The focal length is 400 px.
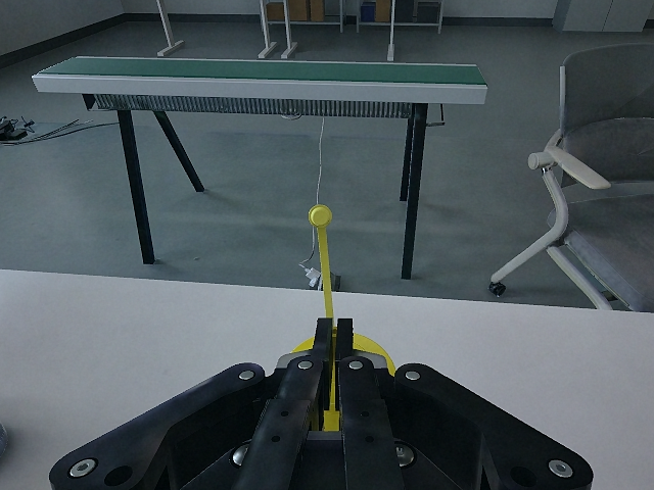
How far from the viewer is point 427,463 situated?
0.316ft

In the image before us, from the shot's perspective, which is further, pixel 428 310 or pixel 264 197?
pixel 264 197

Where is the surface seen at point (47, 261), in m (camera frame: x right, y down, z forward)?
(-1.162, 0.071, 1.735)

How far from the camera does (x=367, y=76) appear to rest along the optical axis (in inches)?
52.27

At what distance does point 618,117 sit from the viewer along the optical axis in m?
1.036

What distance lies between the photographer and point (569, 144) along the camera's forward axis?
99.8 cm

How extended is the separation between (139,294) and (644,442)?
1.792 ft

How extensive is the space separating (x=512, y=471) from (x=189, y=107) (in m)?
1.517

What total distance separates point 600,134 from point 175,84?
1.301m

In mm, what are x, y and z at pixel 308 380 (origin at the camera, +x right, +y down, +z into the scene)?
(-6, 43, 128)

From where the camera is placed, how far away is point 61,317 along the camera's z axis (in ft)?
1.577

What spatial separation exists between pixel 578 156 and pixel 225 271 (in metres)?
1.289

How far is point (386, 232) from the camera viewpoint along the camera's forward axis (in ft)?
5.881

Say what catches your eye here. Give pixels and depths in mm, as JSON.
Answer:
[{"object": "chair", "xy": [641, 266], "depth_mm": 905}]

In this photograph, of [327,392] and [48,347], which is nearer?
[327,392]

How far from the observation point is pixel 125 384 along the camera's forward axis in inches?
16.05

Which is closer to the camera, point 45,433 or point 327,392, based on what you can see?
point 327,392

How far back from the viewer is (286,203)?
2.007 metres
